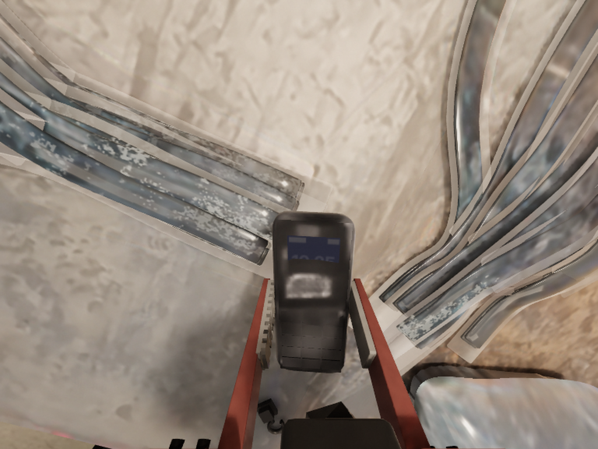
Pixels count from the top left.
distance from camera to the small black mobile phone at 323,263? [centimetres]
10.6
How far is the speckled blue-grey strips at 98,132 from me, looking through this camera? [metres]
0.143
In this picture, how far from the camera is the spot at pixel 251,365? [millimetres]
78
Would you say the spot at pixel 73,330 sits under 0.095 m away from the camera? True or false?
False
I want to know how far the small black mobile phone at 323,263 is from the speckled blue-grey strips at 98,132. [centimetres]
19.7
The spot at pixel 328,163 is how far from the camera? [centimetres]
17.3
